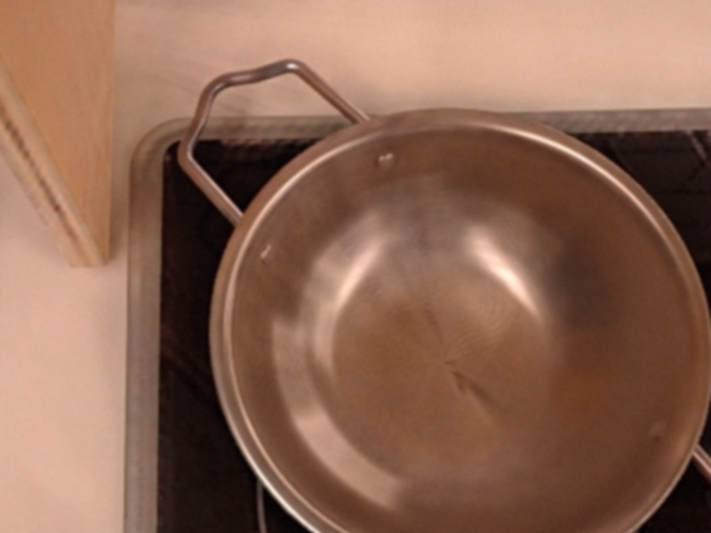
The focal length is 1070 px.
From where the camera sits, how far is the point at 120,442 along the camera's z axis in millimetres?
238

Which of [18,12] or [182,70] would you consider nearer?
[18,12]

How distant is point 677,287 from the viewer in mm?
223

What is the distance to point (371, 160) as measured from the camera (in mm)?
238

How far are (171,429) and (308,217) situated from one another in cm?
5.7

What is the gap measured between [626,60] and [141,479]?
6.25 inches

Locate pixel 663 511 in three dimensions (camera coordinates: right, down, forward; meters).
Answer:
(0.068, 0.054, 0.237)

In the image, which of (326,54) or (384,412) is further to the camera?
(326,54)

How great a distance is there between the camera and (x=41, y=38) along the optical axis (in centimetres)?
18.4

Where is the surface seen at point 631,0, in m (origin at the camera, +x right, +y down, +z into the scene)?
(0.070, -0.068, 0.284)

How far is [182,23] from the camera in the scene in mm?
274

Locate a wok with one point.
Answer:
(528,421)

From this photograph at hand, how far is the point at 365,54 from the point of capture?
0.899ft

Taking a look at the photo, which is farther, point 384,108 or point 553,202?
point 384,108

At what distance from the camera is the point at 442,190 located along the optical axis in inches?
9.73

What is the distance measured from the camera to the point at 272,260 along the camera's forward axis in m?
0.234

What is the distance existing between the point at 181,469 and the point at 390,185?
0.260ft
